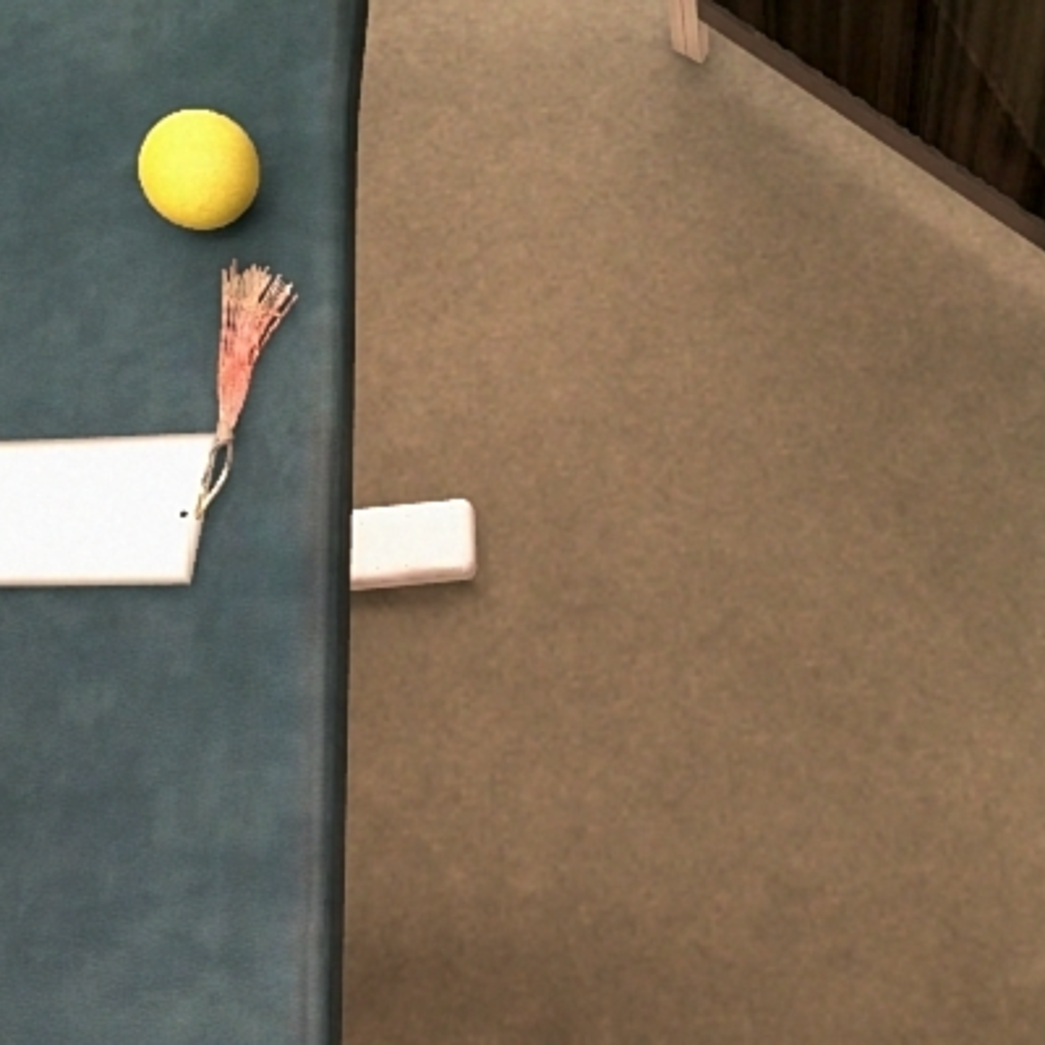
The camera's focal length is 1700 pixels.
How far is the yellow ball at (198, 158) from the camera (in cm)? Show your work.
Physical span ≈ 5.2 cm
Opposite edges: (198, 109), (198, 229)
Span in the image = 229 - 109 = 120 px
Depth = focal length · physical span / span in the image = 1700 · 5.2 / 120 = 73.7 cm
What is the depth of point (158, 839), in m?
0.676
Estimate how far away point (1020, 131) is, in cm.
140.7
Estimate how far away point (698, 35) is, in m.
1.654
